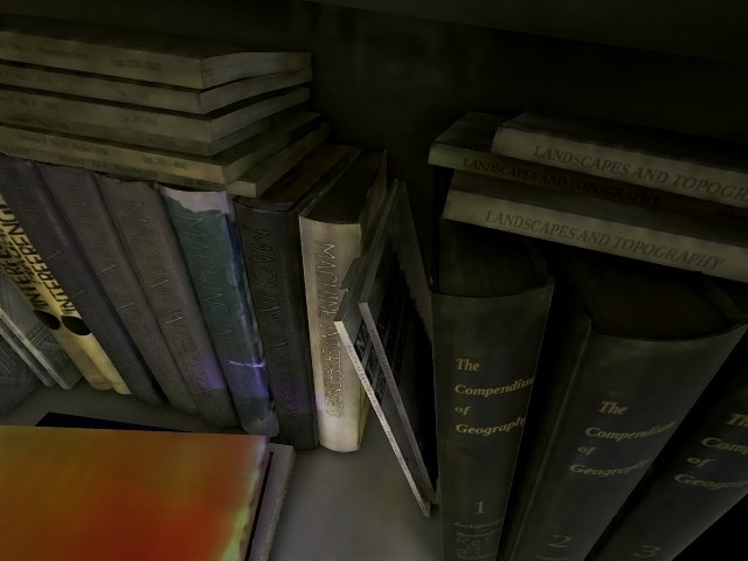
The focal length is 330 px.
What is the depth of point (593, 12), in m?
0.109
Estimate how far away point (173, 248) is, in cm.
21.8
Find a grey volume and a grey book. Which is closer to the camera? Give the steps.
Grey volume: at (34, 207), depth ≈ 22.1 cm
Grey book: at (179, 305), depth ≈ 24.4 cm
Depths: 22.1 < 24.4
Answer: grey volume
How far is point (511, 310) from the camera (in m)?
0.109
